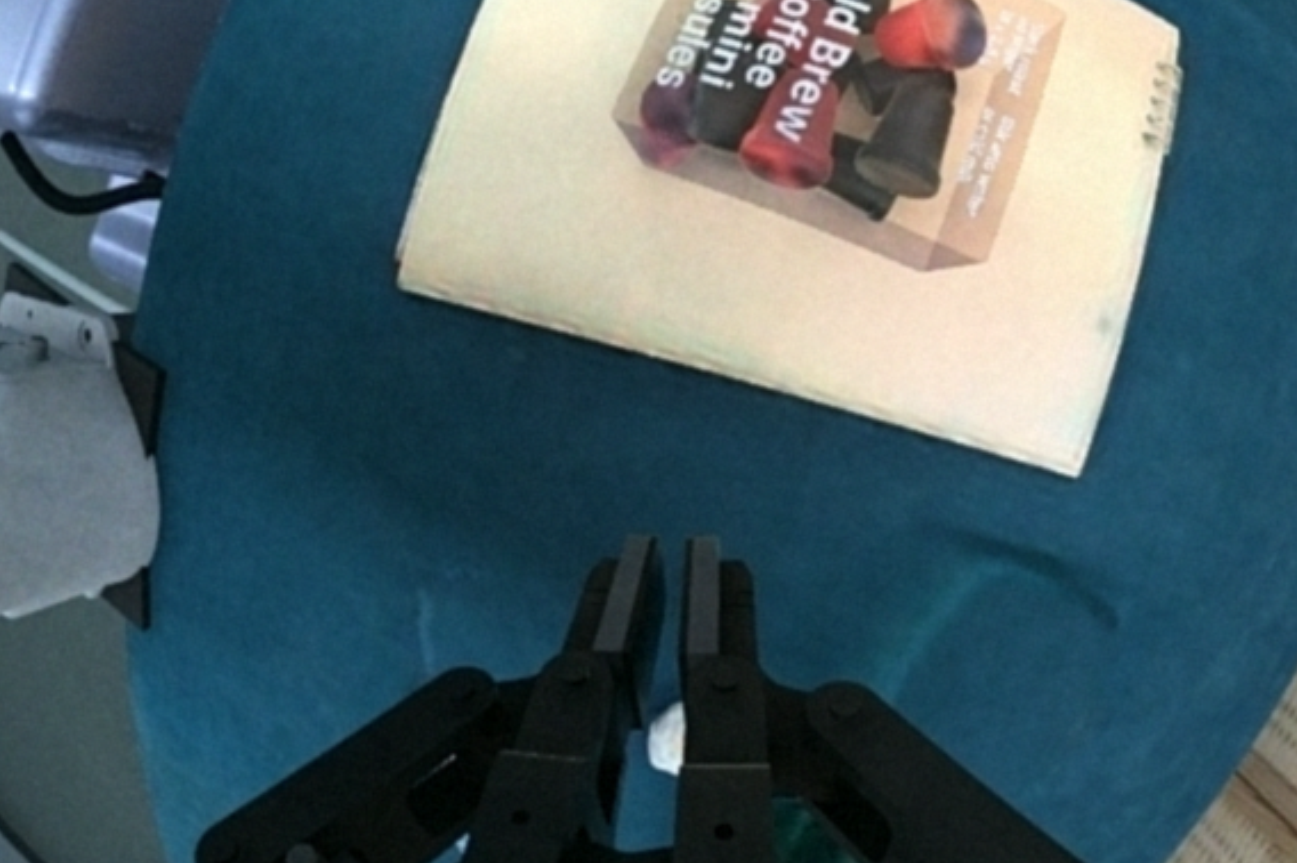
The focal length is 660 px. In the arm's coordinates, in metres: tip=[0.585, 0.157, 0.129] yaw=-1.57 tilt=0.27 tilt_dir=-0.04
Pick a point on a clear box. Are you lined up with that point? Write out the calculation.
Clear box: at (830, 135)
Going straight down, the gripper lands at: (702, 457)
Gap right in the image: about 0.039 m
Gap up in the image: about 0.106 m
Image right, in the arm's axes = (cos(yaw), sin(yaw)) = (cos(-1.57), sin(-1.57)) = (0.001, -1.000)
Image up, in the arm's axes = (-sin(yaw), cos(yaw)) = (1.000, 0.001)
Move = gap right * image right + gap up * image up = 0.039 * (0.001, -1.000) + 0.106 * (1.000, 0.001) = (0.106, -0.039) m
New position = tip + move = (0.585, 0.157) + (0.106, -0.039) = (0.691, 0.118) m
Distance to move = sqrt(0.106^2 + (-0.039)^2) = 0.113 m
Lined up (within 0.02 m)? 0.113 >= 0.02, so no
